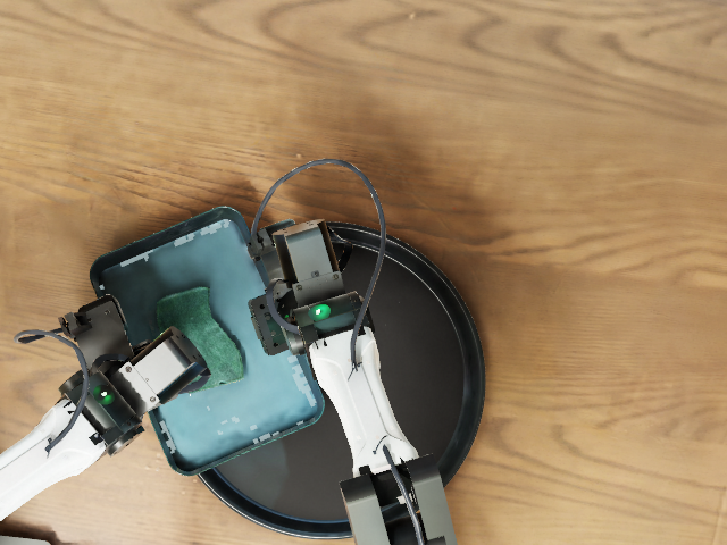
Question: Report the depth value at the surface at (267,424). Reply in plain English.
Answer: The camera is 232 centimeters from the surface at (267,424).

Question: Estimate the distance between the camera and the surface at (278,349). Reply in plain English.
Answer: It's about 224 centimeters away.

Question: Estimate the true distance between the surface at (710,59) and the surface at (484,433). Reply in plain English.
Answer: I get 51 centimeters.

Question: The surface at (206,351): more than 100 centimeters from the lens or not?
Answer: Yes

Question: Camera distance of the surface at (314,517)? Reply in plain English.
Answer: Around 236 centimeters.

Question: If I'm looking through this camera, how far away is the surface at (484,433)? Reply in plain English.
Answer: 238 centimeters.

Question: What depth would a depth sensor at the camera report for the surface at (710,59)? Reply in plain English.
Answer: Maybe 245 centimeters.

